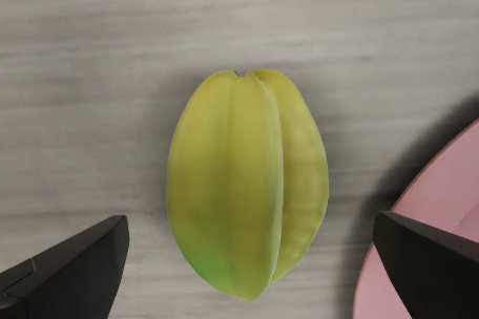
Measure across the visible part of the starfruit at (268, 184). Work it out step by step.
True size ≈ 5.6 cm
Edge pixels: (165, 184), (328, 184)
Size in the image = 328 - 165 = 163 px
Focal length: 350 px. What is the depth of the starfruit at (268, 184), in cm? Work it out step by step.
Distance from the camera = focal length * true size / size in the image = 350 * 5.6 / 163 = 12.0 cm
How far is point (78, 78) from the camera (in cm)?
14.9
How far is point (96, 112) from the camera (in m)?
0.15
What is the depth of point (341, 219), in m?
0.17
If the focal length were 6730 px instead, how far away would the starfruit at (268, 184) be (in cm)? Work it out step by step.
Distance from the camera = focal length * true size / size in the image = 6730 * 5.6 / 163 = 231.2 cm
